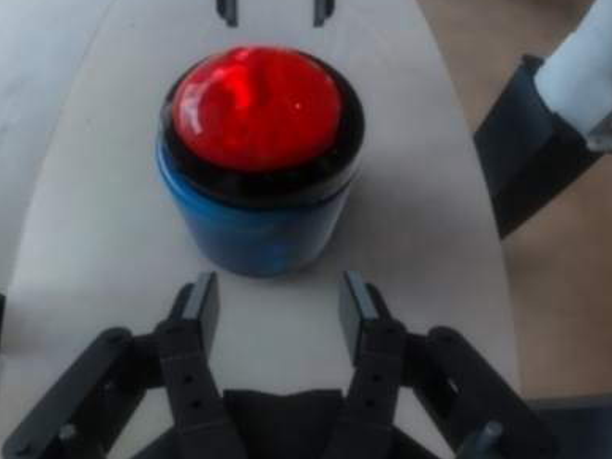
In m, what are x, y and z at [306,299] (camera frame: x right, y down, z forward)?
(0.000, 0.045, 0.241)

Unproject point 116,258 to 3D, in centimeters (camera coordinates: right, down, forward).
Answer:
(-13.3, 1.9, 24.1)

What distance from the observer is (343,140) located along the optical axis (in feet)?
0.548

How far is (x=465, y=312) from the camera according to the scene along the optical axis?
0.808 ft

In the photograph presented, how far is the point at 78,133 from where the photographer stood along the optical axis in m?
0.284

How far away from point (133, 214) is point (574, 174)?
0.661 metres

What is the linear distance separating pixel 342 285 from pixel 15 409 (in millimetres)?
242

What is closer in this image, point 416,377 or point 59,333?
point 416,377

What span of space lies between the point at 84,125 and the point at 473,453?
35.3 centimetres

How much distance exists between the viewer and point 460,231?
27.2 centimetres

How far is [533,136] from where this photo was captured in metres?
0.491

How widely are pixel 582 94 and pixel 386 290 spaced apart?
42.8 centimetres

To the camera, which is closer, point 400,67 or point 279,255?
point 279,255

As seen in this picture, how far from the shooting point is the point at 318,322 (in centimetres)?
23.6

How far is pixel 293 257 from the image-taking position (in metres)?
0.219

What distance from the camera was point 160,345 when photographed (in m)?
0.102

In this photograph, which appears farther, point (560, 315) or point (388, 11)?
point (560, 315)
